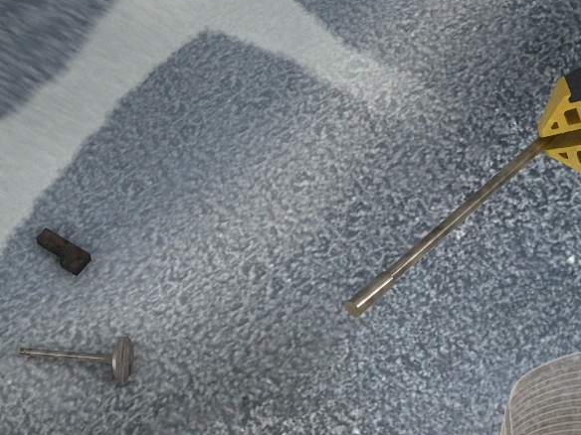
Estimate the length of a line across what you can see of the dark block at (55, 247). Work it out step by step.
Physical size ≈ 4.6 cm
Edges: (37, 237), (85, 266)
Size in the image = sqrt((85 - 37)^2 + (266 - 237)^2) = 56 px
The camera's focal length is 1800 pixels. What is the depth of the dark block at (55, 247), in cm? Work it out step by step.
Distance from the camera = focal length * physical size / size in the image = 1800 * 4.6 / 56 = 147.9 cm
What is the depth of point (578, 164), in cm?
121.1
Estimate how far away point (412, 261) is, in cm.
112.2
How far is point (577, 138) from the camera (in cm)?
121.4
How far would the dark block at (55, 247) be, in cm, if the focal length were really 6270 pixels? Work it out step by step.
Distance from the camera = focal length * physical size / size in the image = 6270 * 4.6 / 56 = 515.0 cm
